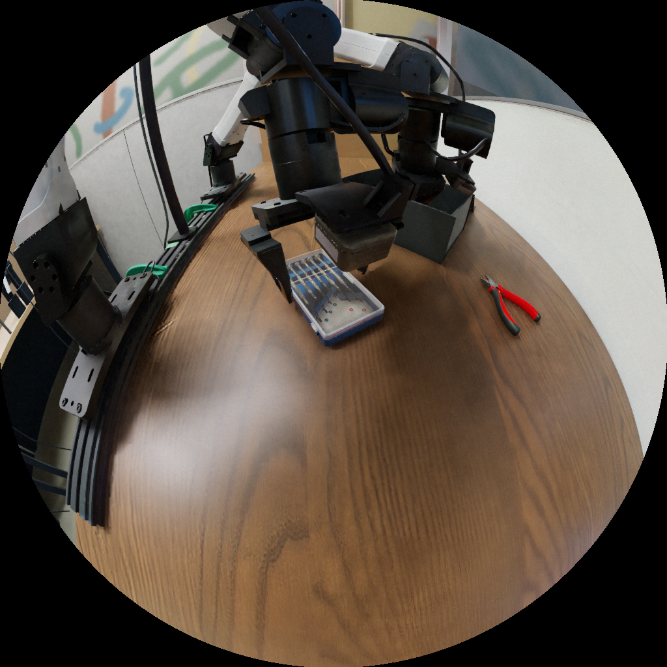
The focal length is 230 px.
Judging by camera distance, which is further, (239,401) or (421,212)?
(421,212)

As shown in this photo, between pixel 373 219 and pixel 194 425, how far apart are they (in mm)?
211

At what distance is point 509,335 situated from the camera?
0.742ft

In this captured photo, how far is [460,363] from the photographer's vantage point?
204mm

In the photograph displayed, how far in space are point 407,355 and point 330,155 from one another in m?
0.19

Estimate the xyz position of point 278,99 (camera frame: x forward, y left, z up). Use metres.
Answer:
(0.103, 0.040, 0.172)

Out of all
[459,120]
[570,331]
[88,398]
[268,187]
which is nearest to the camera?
[88,398]

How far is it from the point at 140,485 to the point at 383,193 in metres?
0.30

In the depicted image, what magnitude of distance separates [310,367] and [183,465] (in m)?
0.14

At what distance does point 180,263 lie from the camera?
11.86 inches

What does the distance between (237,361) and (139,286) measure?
172mm

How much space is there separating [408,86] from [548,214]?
1.461 ft

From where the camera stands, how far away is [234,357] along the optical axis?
0.21m

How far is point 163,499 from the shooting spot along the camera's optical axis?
11.9 cm

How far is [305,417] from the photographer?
175 mm

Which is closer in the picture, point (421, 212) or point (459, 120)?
point (459, 120)

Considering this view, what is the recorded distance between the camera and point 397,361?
207mm

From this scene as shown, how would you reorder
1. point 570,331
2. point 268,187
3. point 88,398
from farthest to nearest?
point 268,187, point 570,331, point 88,398

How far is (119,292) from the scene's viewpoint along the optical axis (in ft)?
0.68

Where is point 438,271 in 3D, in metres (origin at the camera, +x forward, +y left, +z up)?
(0.294, -0.147, 0.087)

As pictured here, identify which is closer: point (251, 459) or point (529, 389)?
point (251, 459)

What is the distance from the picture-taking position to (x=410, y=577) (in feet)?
0.30

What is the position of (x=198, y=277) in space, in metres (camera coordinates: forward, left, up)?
(0.288, 0.196, 0.081)
